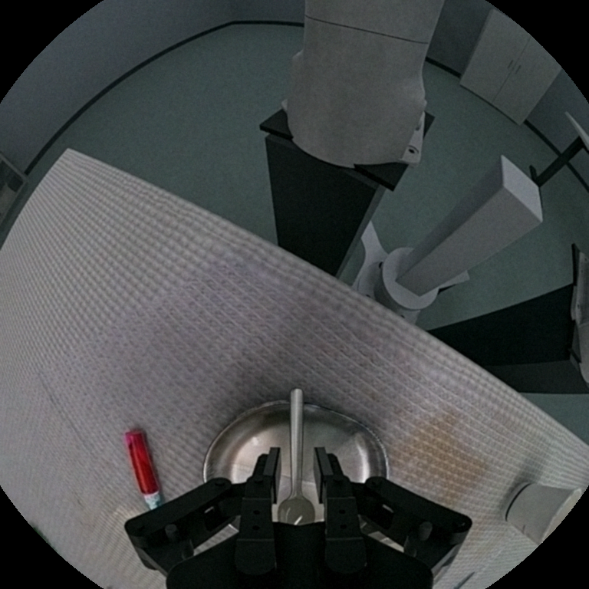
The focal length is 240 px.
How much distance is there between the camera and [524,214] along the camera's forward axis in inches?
7.77

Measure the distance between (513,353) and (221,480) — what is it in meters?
0.478

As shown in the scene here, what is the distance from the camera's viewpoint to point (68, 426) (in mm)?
146

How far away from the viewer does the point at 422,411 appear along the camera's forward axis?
160 mm

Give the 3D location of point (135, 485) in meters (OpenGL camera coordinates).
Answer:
(-0.145, -0.174, -0.137)

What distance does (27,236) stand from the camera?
207 mm

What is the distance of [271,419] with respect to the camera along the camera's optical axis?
0.516 feet

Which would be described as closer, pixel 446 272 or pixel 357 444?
pixel 357 444

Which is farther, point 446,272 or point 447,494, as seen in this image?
point 446,272

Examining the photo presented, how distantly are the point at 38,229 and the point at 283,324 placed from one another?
40.0 centimetres

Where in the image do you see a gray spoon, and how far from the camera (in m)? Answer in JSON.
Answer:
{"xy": [297, 513], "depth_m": 0.136}

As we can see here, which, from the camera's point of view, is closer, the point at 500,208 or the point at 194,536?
the point at 194,536

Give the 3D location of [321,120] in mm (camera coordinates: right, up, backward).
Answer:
(25, 162, -185)

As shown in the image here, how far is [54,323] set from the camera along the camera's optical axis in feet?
0.573

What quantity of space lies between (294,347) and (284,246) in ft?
1.160

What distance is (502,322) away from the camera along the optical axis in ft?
1.223

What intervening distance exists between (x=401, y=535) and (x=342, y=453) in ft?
0.311

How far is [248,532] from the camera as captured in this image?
0.053 meters
